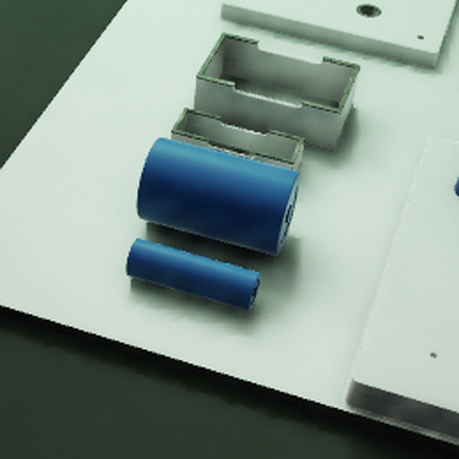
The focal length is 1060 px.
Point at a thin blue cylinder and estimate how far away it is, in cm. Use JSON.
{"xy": [184, 263], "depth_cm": 39.5}
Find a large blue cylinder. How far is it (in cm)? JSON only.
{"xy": [172, 200], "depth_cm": 40.7}
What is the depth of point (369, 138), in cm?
47.5
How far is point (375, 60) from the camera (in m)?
0.52
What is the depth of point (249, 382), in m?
0.38
